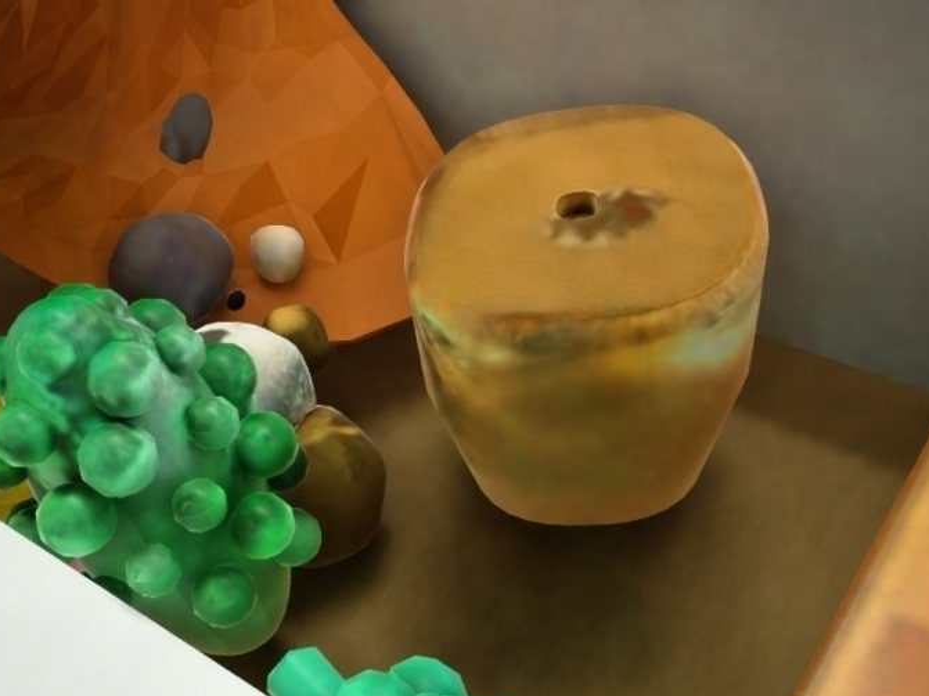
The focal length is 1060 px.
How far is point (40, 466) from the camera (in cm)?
14.3
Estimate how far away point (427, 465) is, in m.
0.221
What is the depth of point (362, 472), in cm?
19.3
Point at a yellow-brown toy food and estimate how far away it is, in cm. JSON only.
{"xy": [625, 248], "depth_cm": 15.8}
